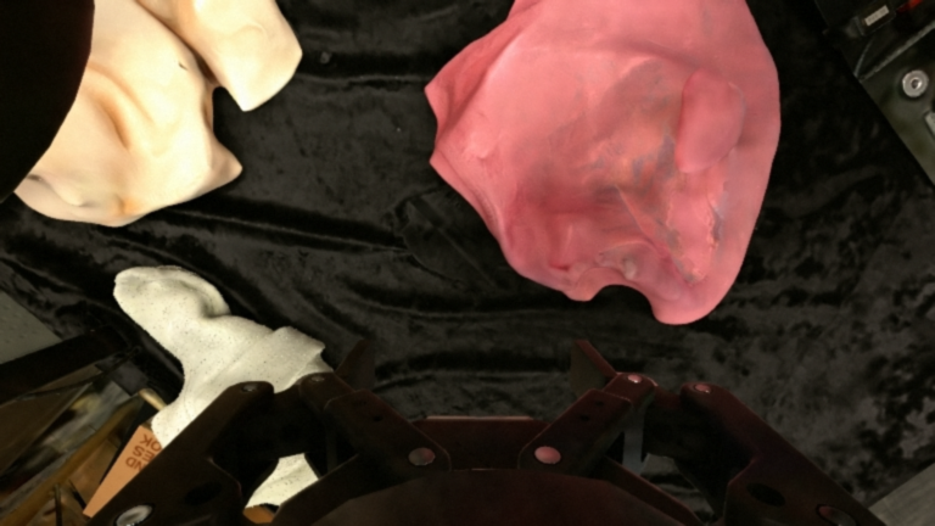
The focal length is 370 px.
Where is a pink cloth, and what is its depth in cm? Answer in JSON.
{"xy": [633, 177], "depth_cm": 26.9}
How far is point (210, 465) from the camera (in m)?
0.078
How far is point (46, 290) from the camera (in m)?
0.300
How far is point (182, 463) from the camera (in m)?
0.079
